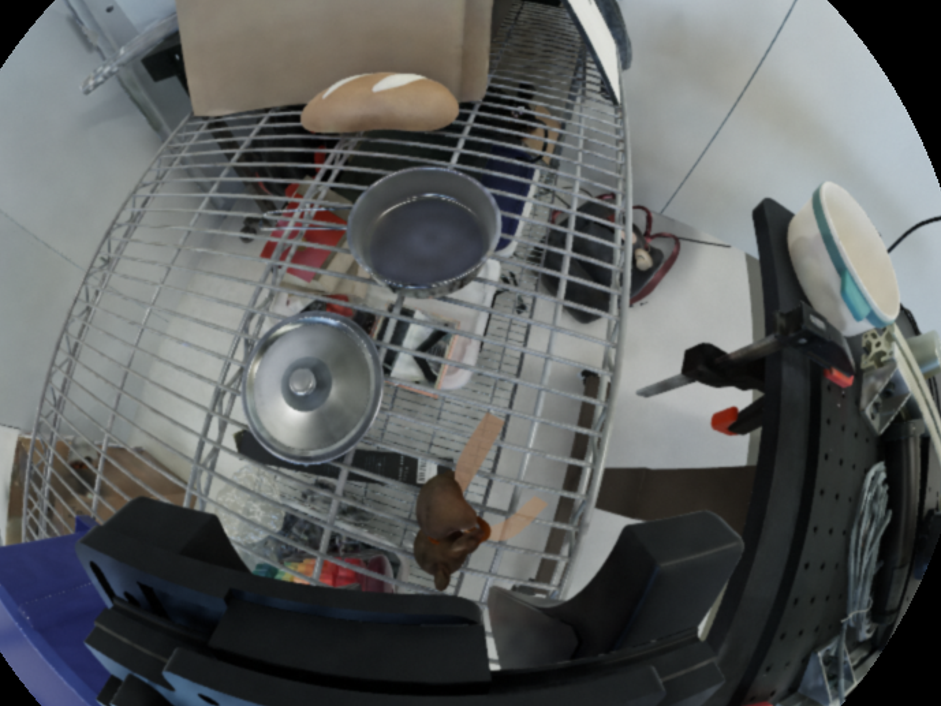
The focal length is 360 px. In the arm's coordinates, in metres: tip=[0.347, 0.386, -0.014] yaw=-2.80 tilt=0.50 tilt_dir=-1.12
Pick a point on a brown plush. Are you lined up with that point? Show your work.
Brown plush: at (443, 542)
Spot straight below the gripper: (430, 570)
Offset right in the picture ≈ 0.006 m
Offset up in the picture ≈ 0.016 m
Picture right, in the arm's axes = (cos(yaw), sin(yaw)) = (cos(-2.80), sin(-2.80)) = (-0.942, -0.335)
Picture up, in the arm's axes = (-sin(yaw), cos(yaw)) = (0.335, -0.942)
Move = offset right × picture right + offset up × picture up = 0.006 × (-0.942, -0.335) + 0.016 × (0.335, -0.942) = (0.000, -0.017) m
New position = tip + move = (0.347, 0.386) + (0.000, -0.017) = (0.347, 0.369) m
Distance to move = √(0.000² + (-0.017)²) = 0.017 m
Lined up (within 0.02 m)? 0.017 < 0.02, so yes
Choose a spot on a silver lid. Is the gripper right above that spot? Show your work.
Silver lid: at (291, 396)
Spot straight below the gripper: (430, 570)
Offset right in the picture ≈ -0.090 m
Offset up in the picture ≈ 0.094 m
Picture right, in the arm's axes = (cos(yaw), sin(yaw)) = (cos(-2.80), sin(-2.80)) = (-0.942, -0.335)
Picture up, in the arm's axes = (-sin(yaw), cos(yaw)) = (0.335, -0.942)
Move = offset right × picture right + offset up × picture up = -0.090 × (-0.942, -0.335) + 0.094 × (0.335, -0.942) = (0.116, -0.058) m
New position = tip + move = (0.347, 0.386) + (0.116, -0.058) = (0.463, 0.328) m
Distance to move = √(0.116² + (-0.058)²) = 0.130 m
Lined up (within 0.02 m)? 0.130 ≥ 0.02, so no
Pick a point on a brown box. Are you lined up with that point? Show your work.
Brown box: at (327, 21)
Spot straight below the gripper: (430, 570)
Offset right in the picture ≈ -0.111 m
Offset up in the picture ≈ 0.434 m
Picture right, in the arm's axes = (cos(yaw), sin(yaw)) = (cos(-2.80), sin(-2.80)) = (-0.942, -0.335)
Picture up, in the arm's axes = (-sin(yaw), cos(yaw)) = (0.335, -0.942)
Move = offset right × picture right + offset up × picture up = -0.111 × (-0.942, -0.335) + 0.434 × (0.335, -0.942) = (0.250, -0.372) m
New position = tip + move = (0.347, 0.386) + (0.250, -0.372) = (0.597, 0.014) m
Distance to move = √(0.250² + (-0.372)²) = 0.448 m
Lined up (within 0.02 m)? 0.448 ≥ 0.02, so no
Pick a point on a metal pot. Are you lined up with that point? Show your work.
Metal pot: at (432, 245)
Spot straight below the gripper: (430, 570)
Offset right in the picture ≈ -0.006 m
Offset up in the picture ≈ 0.202 m
Picture right, in the arm's axes = (cos(yaw), sin(yaw)) = (cos(-2.80), sin(-2.80)) = (-0.942, -0.335)
Picture up, in the arm's axes = (-sin(yaw), cos(yaw)) = (0.335, -0.942)
Move = offset right × picture right + offset up × picture up = -0.006 × (-0.942, -0.335) + 0.202 × (0.335, -0.942) = (0.073, -0.188) m
New position = tip + move = (0.347, 0.386) + (0.073, -0.188) = (0.420, 0.198) m
Distance to move = √(0.073² + (-0.188)²) = 0.202 m
Lined up (within 0.02 m)? 0.202 ≥ 0.02, so no
